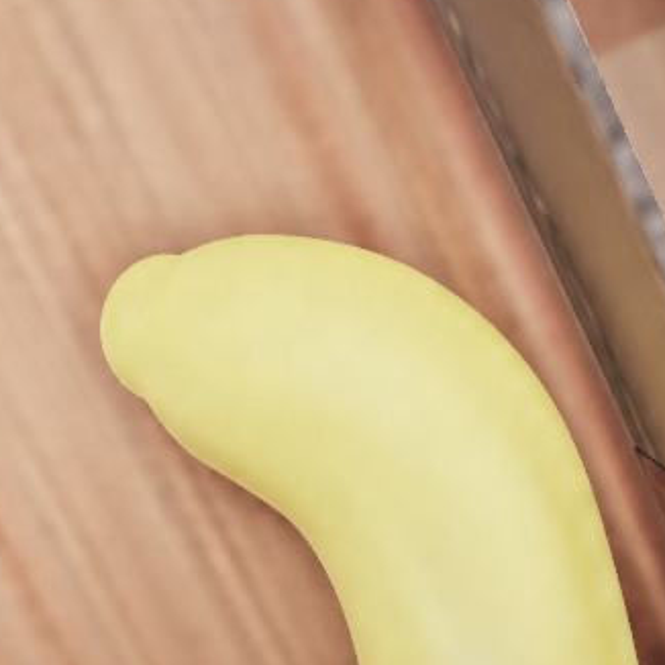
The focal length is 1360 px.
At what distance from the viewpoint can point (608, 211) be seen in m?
0.083

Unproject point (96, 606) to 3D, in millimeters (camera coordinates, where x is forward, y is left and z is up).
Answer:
(102, 18, -20)

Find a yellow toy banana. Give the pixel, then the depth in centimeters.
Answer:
(258, 347), 8.5 centimeters

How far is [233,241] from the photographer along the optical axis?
0.090 meters

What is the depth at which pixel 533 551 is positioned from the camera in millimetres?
84

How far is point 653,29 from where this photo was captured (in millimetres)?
101

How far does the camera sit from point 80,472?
0.102 meters

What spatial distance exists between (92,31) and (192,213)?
0.014 meters

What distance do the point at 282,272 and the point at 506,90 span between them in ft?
0.066

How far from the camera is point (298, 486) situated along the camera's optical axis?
86mm

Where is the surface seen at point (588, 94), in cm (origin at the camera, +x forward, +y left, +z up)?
(7.8, -1.5, 1.4)

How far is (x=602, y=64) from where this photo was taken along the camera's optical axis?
0.101 meters

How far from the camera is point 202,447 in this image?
90 mm

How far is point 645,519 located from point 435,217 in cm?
2.8

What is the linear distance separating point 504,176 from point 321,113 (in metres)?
0.014
